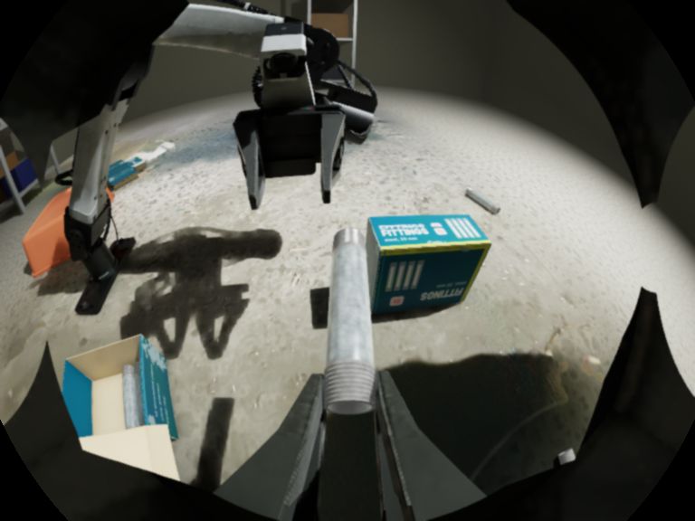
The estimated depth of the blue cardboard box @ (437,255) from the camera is 27.6 cm.
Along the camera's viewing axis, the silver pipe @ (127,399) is 19.6 cm out.
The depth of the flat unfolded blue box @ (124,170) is 70.1 cm.
